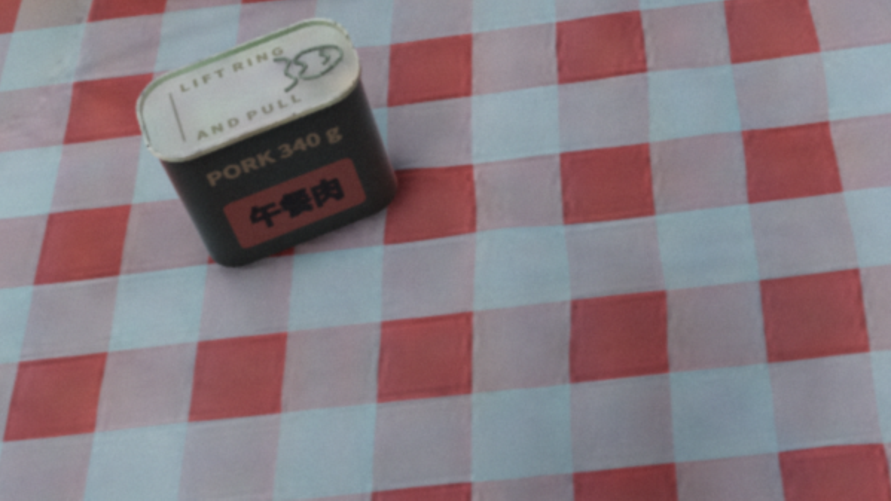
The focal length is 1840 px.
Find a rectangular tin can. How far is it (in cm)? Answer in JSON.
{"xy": [265, 171], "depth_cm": 77.8}
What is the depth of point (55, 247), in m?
0.843
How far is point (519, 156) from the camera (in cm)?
83.2
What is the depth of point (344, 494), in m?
0.731
